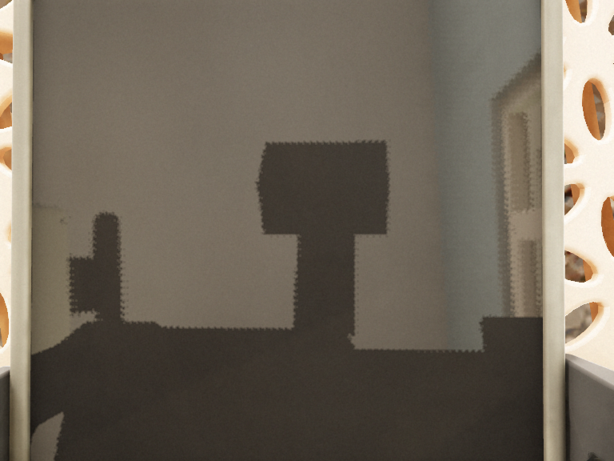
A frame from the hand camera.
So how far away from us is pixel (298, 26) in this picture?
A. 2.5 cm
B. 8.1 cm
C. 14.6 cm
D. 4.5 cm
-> B
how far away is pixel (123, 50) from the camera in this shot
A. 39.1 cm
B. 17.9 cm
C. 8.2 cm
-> C
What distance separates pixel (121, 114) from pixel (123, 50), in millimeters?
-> 9 mm
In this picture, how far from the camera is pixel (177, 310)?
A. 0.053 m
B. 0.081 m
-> B
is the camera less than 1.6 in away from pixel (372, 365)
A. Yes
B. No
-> B
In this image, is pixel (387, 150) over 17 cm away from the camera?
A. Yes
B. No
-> B
